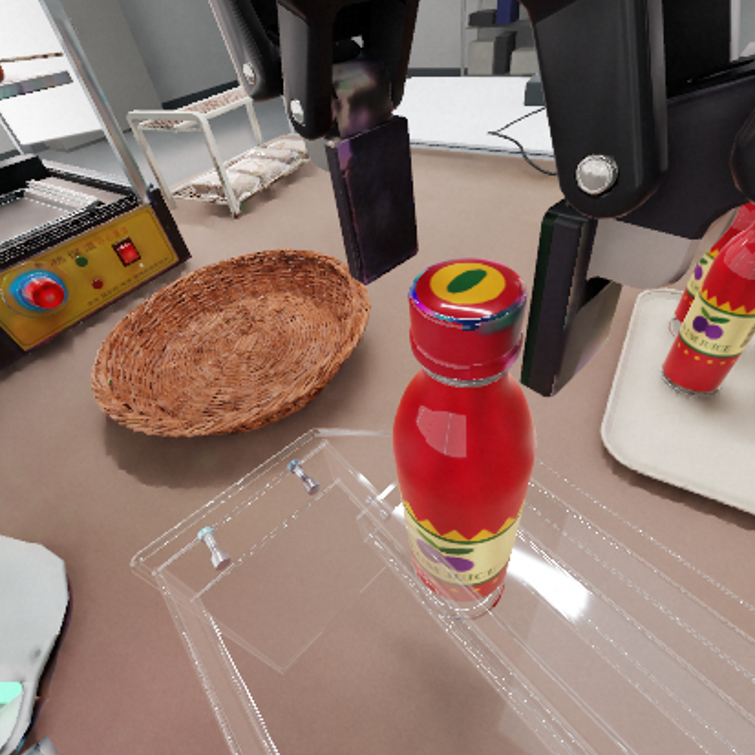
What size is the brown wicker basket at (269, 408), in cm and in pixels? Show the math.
True size ≈ 28.4 cm
Edge pixels: (91, 386), (370, 307)
Size in pixels = √((370 - 91)² + (386 - 307)²) = 290 px
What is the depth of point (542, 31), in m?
0.05
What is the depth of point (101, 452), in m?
0.41
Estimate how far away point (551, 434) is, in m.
0.37
